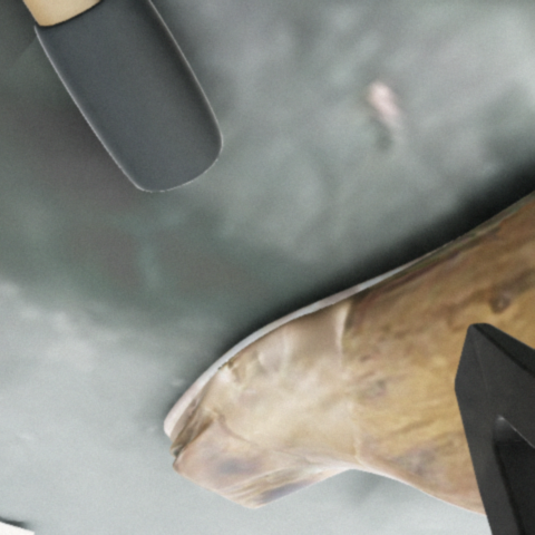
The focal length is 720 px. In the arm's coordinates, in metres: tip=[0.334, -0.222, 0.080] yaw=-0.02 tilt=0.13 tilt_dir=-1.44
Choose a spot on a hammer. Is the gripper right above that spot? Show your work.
Hammer: pixel (119, 100)
Going straight down, the gripper lands at: (172, 13)
Offset right in the picture ≈ -0.016 m
Offset up in the picture ≈ -0.012 m
Picture right, in the arm's axes = (cos(yaw), sin(yaw)) = (cos(-0.02), sin(-0.02)) = (1.000, -0.020)
Picture up, in the arm's axes = (-sin(yaw), cos(yaw)) = (0.020, 1.000)
Move = offset right × picture right + offset up × picture up = -0.016 × (1.000, -0.020) + (-0.012) × (0.020, 1.000) = (-0.016, -0.012) m
Target = tip + move = (0.334, -0.222) + (-0.016, -0.012) = (0.318, -0.234) m
Distance to move = √((-0.016)² + (-0.012)²) = 0.02000 m
Lined up (within 0.02 m)? 0.02000 ≥ 0.02, so no
